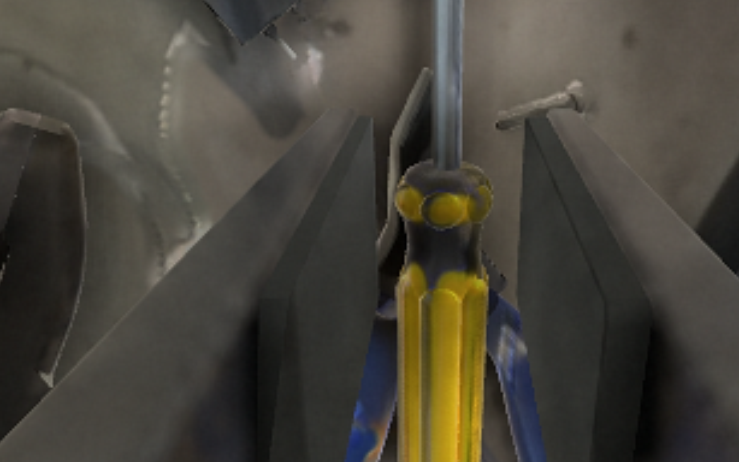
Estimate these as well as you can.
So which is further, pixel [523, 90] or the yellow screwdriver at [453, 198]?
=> That's pixel [523, 90].
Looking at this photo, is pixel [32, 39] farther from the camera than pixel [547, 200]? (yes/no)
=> yes
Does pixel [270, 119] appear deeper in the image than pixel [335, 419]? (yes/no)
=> yes
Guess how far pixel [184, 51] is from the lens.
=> 10.2 cm.
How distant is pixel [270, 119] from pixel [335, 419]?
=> About 6.0 cm, straight-line.
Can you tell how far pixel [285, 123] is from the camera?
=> Around 11.1 cm.
